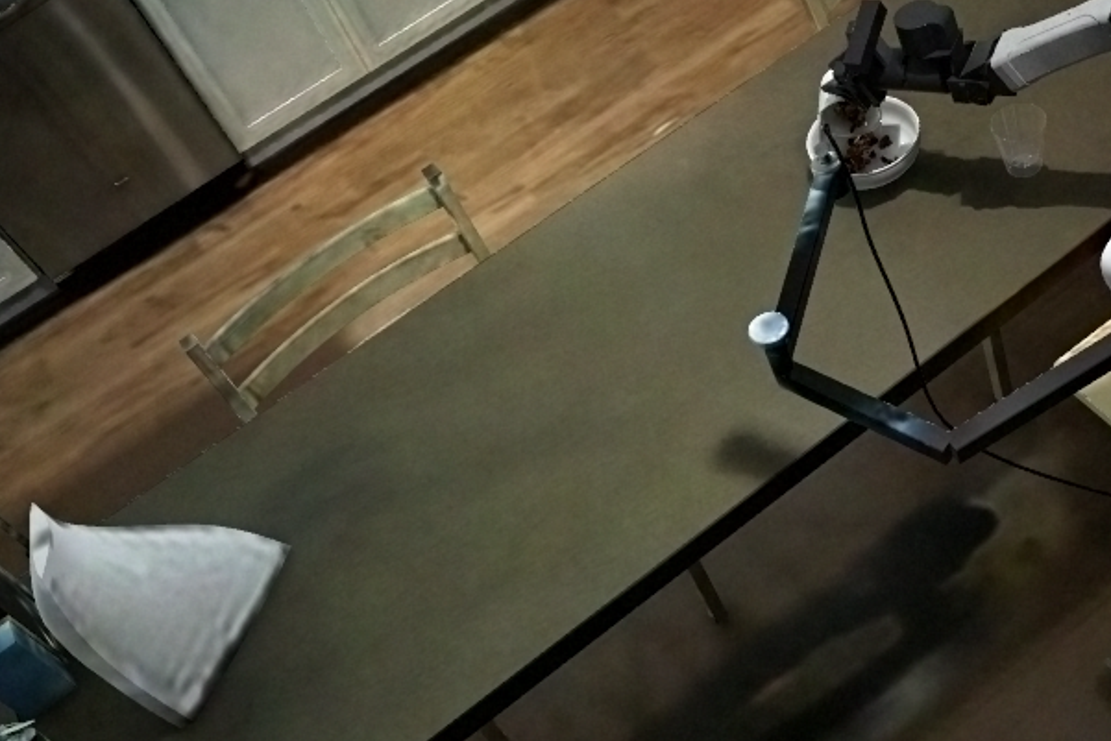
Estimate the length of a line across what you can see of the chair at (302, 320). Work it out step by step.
Real span ≈ 47.3 cm
Opposite edges: (212, 384), (463, 207)
Apparent span = √((463 - 212)² + (384 - 207)²) = 307 px
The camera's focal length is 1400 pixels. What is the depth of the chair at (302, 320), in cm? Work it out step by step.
Depth = focal length × real span / apparent span = 1400 × 47.3 / 307 = 215.7 cm
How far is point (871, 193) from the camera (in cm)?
201.0
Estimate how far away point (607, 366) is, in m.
1.928
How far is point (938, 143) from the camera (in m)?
2.040
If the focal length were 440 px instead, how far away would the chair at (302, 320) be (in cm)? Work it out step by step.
Depth = focal length × real span / apparent span = 440 × 47.3 / 307 = 67.8 cm
